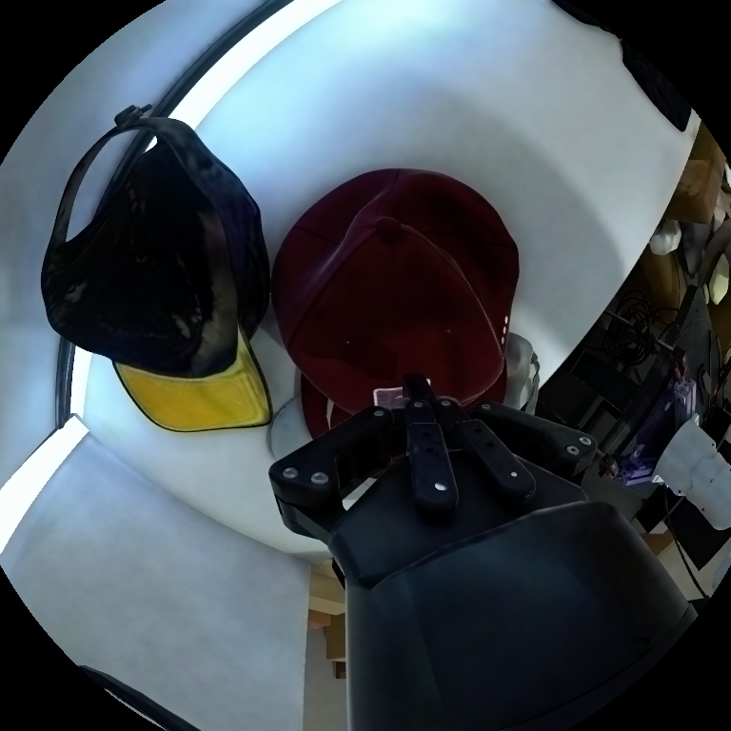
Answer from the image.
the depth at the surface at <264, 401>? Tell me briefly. It's roughly 23.0 centimeters from the lens.
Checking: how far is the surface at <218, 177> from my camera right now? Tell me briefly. Looks like 11.8 centimeters.
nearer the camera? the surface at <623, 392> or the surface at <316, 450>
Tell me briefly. That's the surface at <316, 450>.
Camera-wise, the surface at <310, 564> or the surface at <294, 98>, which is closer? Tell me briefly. The nearer one is the surface at <294, 98>.
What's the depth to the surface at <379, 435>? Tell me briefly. I'd say 11.6 centimeters.
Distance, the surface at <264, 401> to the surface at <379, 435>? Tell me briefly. My estimate is 14.7 centimeters.
